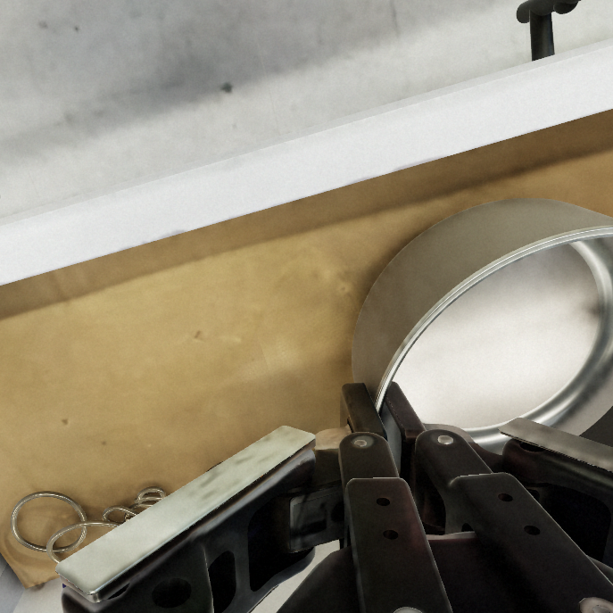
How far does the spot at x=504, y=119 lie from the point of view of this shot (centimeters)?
11.9 cm.
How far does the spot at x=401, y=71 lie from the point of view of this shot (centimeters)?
64.7 cm.
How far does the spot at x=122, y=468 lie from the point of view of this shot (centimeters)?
23.0 cm.
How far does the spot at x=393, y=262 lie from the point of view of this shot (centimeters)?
18.6 cm.
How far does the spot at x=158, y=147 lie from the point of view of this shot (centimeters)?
64.3 cm.
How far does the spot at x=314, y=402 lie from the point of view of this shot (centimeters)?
22.9 cm.
